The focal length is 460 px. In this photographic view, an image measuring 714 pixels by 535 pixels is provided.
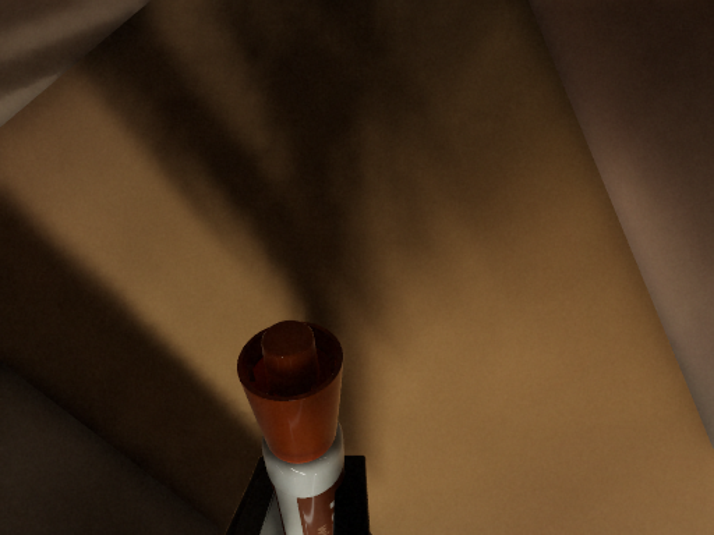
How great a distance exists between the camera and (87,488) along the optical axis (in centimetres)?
15.0

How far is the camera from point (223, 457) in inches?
6.77

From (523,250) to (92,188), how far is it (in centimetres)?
12.5

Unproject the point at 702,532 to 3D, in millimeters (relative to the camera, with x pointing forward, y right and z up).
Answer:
(210, 159, -122)

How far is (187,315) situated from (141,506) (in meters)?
0.08

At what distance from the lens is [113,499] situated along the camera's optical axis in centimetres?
15.6

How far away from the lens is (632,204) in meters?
0.12

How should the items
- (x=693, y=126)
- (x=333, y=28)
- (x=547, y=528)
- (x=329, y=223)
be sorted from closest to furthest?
(x=693, y=126) → (x=333, y=28) → (x=329, y=223) → (x=547, y=528)

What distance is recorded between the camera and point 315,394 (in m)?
0.08

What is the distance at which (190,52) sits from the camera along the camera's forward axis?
11.1cm

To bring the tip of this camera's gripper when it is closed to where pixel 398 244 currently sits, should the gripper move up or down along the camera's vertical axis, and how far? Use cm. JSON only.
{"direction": "up", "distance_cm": 6.5}

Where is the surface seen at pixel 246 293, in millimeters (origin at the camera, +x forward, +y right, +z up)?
(142, -34, -8)

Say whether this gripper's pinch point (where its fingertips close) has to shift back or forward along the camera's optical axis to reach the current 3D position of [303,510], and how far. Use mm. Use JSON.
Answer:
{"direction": "back", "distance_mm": 18}

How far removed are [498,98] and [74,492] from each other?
17.5cm

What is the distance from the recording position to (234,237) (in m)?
0.13

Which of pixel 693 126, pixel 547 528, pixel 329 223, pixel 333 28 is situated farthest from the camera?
pixel 547 528

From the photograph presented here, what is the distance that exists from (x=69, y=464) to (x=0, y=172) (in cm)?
9.4

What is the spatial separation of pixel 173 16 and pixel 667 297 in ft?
0.51

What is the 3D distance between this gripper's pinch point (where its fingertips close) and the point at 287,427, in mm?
48

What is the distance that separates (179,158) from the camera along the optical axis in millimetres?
122

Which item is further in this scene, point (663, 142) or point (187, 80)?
point (187, 80)

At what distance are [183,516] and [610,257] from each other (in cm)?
18.1

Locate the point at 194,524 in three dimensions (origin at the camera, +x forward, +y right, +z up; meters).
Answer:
(0.180, -0.064, -0.101)

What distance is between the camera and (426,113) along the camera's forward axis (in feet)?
0.40

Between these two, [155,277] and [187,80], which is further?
[155,277]

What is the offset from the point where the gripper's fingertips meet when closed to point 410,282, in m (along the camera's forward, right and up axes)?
(0.025, 0.028, 0.054)

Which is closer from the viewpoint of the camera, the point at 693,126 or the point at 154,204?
the point at 693,126
